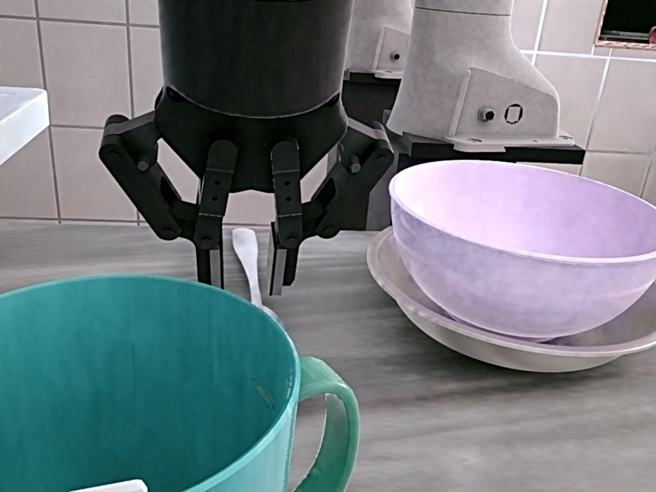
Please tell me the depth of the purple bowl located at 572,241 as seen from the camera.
39.1 cm
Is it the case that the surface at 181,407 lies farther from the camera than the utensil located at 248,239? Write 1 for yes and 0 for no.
0
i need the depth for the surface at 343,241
45.2 cm
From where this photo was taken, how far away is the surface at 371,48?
113.8 cm
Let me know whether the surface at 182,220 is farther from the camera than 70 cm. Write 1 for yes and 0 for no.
0
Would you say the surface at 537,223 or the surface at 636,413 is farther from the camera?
the surface at 537,223
